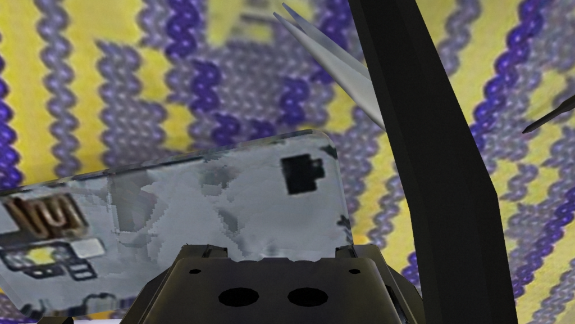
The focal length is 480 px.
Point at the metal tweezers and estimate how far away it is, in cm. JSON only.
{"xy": [323, 52], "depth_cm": 15.8}
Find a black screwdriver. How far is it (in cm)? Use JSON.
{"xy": [564, 105], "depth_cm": 17.0}
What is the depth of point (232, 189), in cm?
19.4
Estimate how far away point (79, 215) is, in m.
0.20
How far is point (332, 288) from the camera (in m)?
0.07
